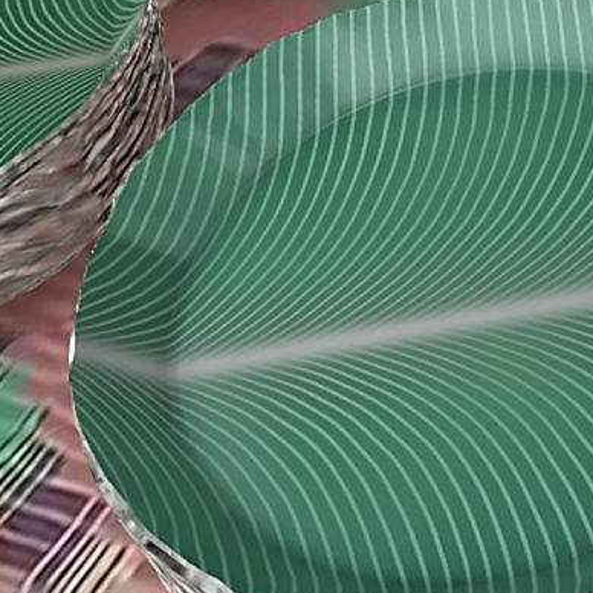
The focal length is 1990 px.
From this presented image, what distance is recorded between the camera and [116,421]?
0.779m

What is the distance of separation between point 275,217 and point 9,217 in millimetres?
304

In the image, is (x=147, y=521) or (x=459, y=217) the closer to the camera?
(x=147, y=521)

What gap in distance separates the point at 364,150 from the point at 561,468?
0.193 metres

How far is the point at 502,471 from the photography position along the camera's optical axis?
0.732m

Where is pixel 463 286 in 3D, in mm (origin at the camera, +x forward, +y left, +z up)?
(792, -67, 4)

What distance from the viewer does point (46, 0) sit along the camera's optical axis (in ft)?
4.108

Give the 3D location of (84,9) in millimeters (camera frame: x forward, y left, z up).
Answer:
(1230, 130, 176)

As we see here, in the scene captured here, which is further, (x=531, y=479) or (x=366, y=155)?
(x=366, y=155)

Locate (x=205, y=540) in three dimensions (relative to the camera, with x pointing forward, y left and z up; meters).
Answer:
(0.733, 0.033, -0.090)

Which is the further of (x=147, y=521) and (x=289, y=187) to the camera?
(x=289, y=187)

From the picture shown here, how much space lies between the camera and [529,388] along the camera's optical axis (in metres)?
0.752

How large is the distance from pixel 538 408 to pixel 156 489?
0.147 m

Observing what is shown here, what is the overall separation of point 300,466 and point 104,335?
0.104 m

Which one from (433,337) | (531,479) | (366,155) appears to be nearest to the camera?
(531,479)

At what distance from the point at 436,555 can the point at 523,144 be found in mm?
199

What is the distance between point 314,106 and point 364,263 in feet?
0.301

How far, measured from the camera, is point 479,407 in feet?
2.471

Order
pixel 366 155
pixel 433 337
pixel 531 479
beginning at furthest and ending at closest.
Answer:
pixel 366 155 > pixel 433 337 > pixel 531 479

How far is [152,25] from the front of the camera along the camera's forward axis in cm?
118.1

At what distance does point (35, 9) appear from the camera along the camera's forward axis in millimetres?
1248

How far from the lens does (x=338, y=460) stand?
757mm

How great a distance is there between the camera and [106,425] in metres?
0.775
